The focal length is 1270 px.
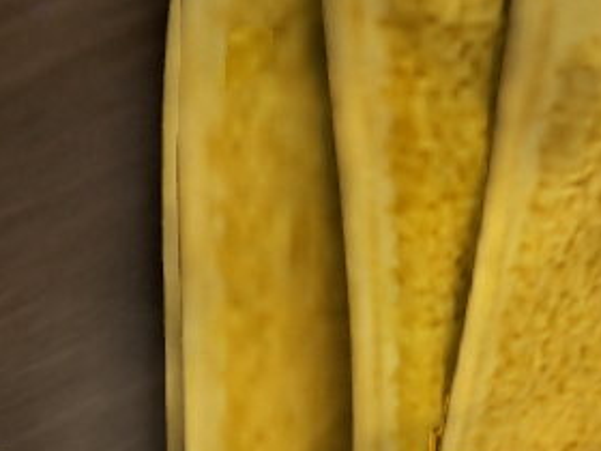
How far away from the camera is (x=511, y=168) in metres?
0.14

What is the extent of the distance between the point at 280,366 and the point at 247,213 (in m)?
0.02

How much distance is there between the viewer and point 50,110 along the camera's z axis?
0.14 m

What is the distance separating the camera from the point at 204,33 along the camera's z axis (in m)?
0.14

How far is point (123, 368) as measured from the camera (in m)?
0.16

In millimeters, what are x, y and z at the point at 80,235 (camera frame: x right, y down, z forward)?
(-27, 1, 152)

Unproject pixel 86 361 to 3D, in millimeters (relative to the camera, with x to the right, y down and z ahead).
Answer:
(-28, 18, 162)

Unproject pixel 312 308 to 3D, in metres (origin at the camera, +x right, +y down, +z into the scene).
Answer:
(0.001, 0.010, 0.154)

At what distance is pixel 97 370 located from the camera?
0.536 ft

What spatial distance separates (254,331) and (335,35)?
0.04m

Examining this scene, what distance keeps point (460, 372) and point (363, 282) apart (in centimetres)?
1.8

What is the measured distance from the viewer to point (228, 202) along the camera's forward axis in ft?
0.48

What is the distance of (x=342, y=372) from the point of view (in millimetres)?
159

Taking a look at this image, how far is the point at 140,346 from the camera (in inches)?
6.41

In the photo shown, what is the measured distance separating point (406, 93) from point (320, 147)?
0.01m

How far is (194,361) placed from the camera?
0.505 ft
